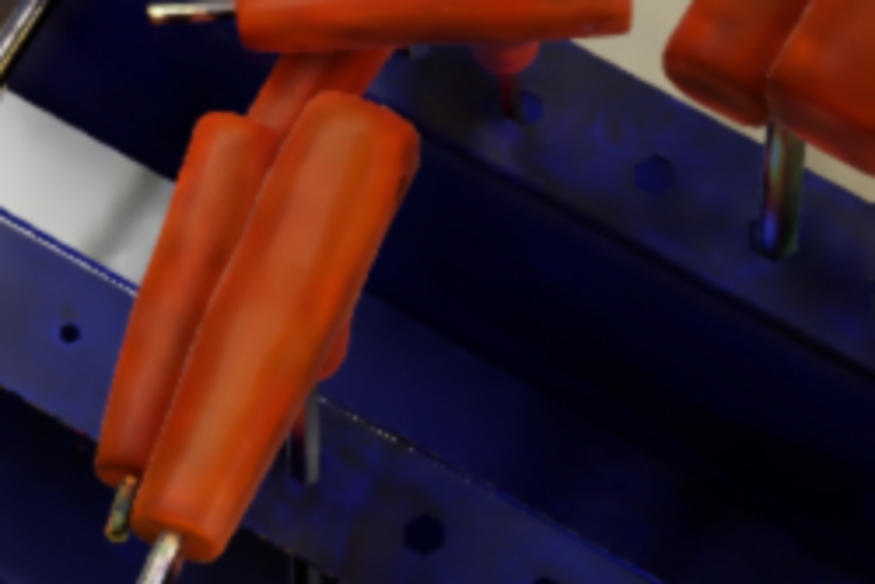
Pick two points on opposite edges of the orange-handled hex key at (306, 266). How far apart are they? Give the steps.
Real span ≈ 7.3 cm
Edges: (199, 560), (367, 101)
Span in the image = sqrt((367 - 199)^2 + (560 - 101)^2) = 489 px
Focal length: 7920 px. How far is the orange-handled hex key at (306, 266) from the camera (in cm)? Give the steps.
Distance from the camera = focal length * real span / span in the image = 7920 * 7.3 / 489 = 118.2 cm
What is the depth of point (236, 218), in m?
1.162
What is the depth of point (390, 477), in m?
1.206
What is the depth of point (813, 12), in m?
1.080
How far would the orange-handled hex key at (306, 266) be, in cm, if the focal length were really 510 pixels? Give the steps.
Distance from the camera = focal length * real span / span in the image = 510 * 7.3 / 489 = 7.6 cm
